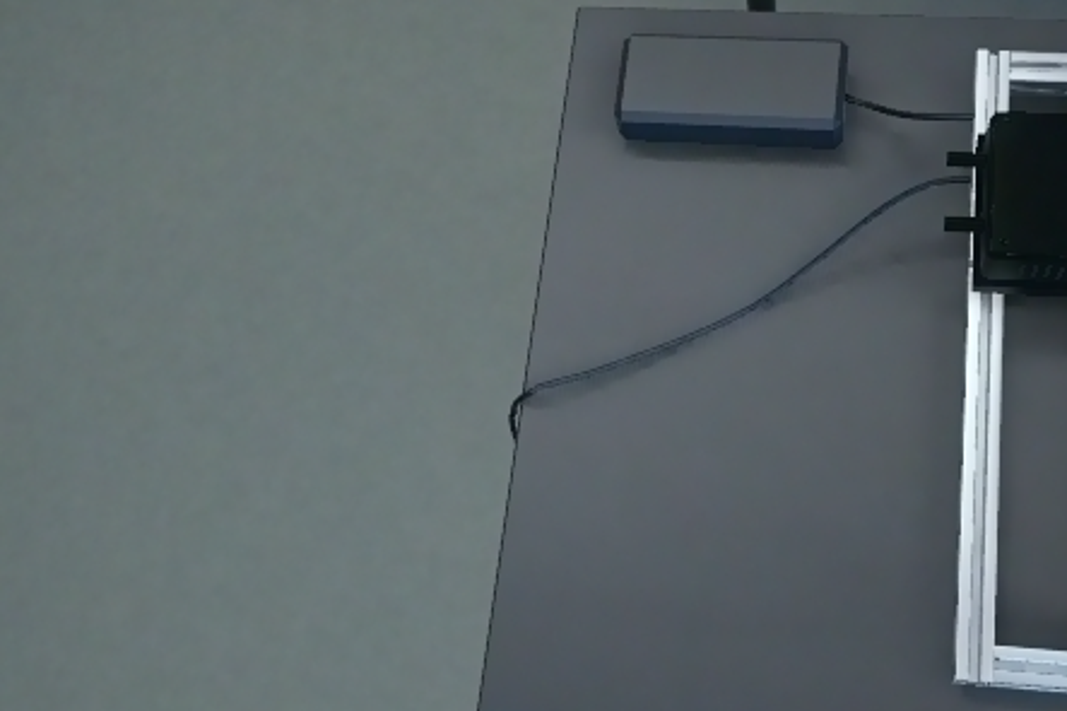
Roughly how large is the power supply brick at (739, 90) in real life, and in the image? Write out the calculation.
Real size: about 13.9 cm
Opposite edges: (617, 87), (845, 94)
Size in the image = sqrt((845 - 617)^2 + (94 - 87)^2) = 228 px
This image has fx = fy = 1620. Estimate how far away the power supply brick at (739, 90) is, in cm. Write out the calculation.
Depth = focal length * real size / size in the image = 1620 * 13.9 / 228 = 98.8 cm
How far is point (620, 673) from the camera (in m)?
0.925
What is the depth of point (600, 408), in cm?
97.8
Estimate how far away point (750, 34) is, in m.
1.043
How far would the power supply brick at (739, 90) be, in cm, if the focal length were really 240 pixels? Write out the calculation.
Depth = focal length * real size / size in the image = 240 * 13.9 / 228 = 14.6 cm
